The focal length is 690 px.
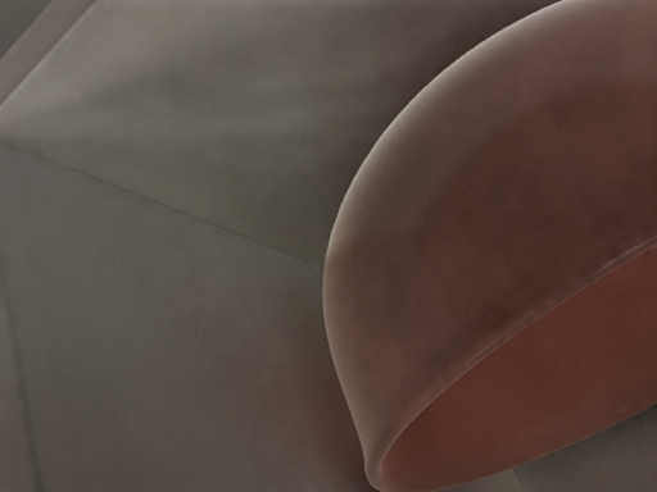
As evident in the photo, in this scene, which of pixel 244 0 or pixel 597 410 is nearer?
pixel 244 0

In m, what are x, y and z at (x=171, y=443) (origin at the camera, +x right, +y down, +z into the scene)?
(-0.027, 0.035, 0.121)

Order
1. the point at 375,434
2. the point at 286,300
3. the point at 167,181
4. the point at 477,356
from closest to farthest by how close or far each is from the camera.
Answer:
the point at 477,356 → the point at 375,434 → the point at 167,181 → the point at 286,300

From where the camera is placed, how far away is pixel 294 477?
0.143 meters

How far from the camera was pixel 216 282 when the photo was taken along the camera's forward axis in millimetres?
166

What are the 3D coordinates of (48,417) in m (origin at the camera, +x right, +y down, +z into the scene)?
(-0.042, 0.026, 0.104)

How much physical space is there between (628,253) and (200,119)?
93 mm

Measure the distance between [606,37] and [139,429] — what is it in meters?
0.101

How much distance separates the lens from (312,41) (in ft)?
0.474

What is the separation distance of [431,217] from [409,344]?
0.072 ft

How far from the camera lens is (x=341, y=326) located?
5.52 inches

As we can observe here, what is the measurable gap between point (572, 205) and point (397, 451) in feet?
0.308

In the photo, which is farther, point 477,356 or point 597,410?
point 597,410

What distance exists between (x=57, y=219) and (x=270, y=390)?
5.9cm

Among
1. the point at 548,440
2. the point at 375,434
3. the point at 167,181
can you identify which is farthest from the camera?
the point at 548,440

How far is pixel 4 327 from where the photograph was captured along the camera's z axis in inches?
4.32

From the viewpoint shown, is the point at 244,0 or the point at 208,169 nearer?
the point at 244,0

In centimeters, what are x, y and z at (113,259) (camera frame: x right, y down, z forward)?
(-4.4, 0.3, 14.0)

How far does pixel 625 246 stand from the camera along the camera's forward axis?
9.4cm

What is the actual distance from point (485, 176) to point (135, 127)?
0.075 meters

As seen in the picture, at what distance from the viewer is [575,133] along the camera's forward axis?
106mm

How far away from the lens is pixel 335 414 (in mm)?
173

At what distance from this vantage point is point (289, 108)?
158 millimetres
